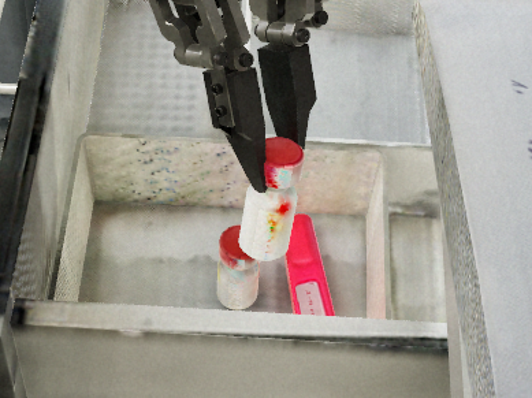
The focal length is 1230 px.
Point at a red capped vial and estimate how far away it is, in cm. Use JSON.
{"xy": [270, 237], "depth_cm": 56.1}
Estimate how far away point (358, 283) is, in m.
0.72
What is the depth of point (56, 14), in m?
0.66
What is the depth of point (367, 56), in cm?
83.5
